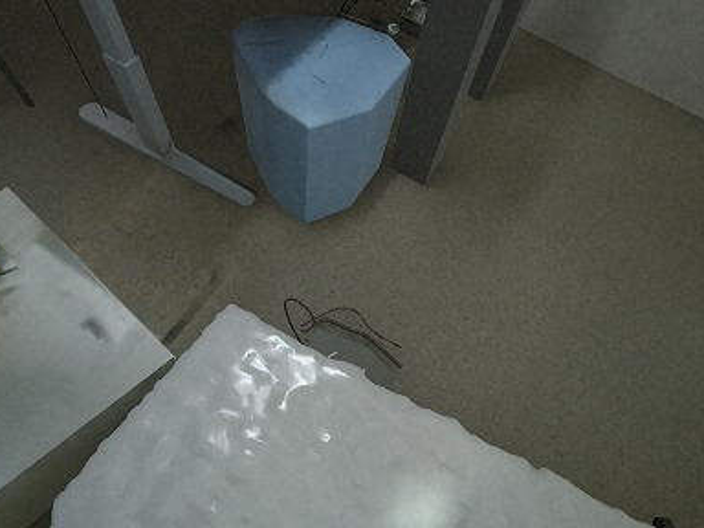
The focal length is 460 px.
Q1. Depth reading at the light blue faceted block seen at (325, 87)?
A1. Approximately 3.7 ft.

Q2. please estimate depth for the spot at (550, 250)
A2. Approximately 4.9 ft.

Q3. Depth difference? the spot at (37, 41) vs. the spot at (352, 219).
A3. Approximately 0.8 ft.

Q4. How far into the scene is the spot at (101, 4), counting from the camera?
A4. Approximately 3.4 ft.

